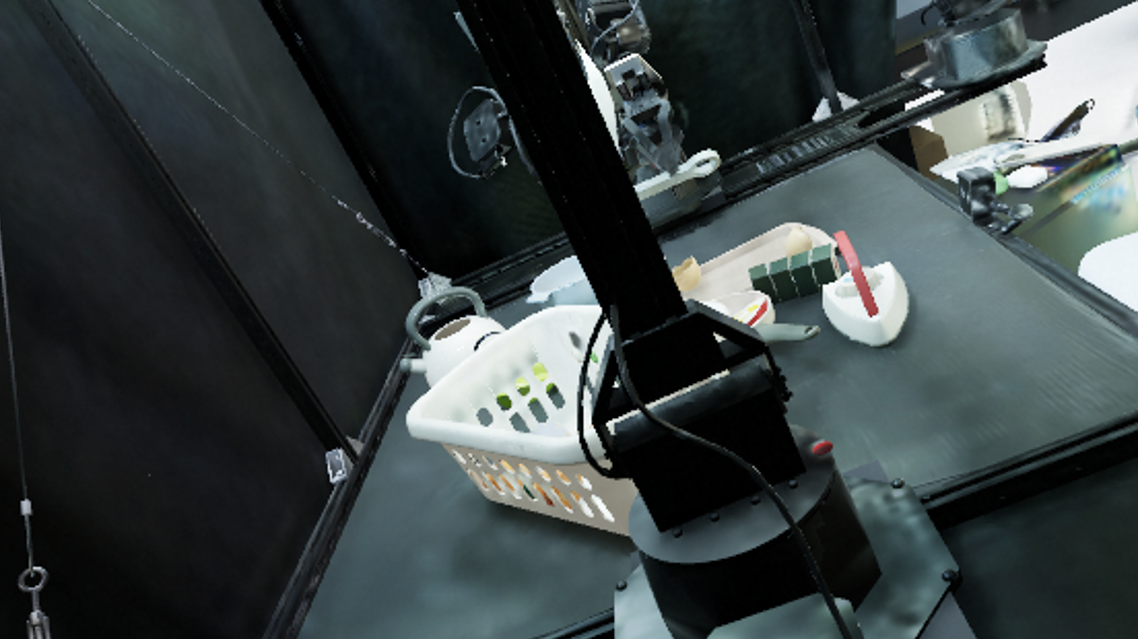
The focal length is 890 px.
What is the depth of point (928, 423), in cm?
66.1
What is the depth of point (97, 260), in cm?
76.5
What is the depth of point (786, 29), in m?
1.430
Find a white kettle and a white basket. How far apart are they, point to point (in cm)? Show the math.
White kettle: at (438, 349), depth ≈ 110.2 cm
White basket: at (477, 378), depth ≈ 84.2 cm
Gap in the image plane ≈ 10.2 cm
Depth gap = 110.2 - 84.2 = 26.0 cm
Total distance = √(gap in the image plane² + depth gap²) = √(10.2² + 26.0²) = 27.9 cm
